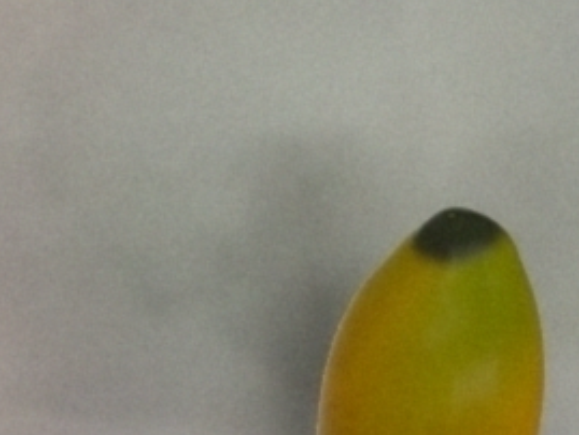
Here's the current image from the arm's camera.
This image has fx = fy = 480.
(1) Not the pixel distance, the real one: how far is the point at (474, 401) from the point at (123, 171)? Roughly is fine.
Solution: 9 cm.
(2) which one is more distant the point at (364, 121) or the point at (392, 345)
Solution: The point at (364, 121).
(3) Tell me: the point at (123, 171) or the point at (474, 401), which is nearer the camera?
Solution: The point at (474, 401).
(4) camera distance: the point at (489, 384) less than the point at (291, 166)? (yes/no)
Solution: Yes.
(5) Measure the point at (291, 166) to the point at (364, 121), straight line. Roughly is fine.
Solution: 2 cm.
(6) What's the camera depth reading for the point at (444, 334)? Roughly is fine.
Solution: 6 cm.
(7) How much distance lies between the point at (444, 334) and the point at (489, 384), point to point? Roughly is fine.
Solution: 1 cm.
